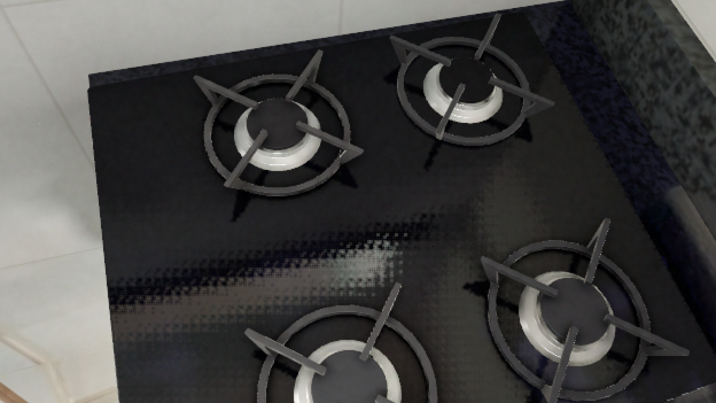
Looking at this photo, what's the depth of the spot at pixel (x=545, y=247)? About 608 millimeters.
What's the depth of the stove burner grate at (x=661, y=343) in this frame? About 535 millimeters.
So how far away from us is the spot at pixel (x=551, y=347) in this picture? About 557 millimeters.
From the camera, how far is the spot at pixel (x=142, y=167)? About 623 millimeters.
Tell me how far into the scene the spot at pixel (x=47, y=69) sits, measured from the camera. About 663 millimeters.
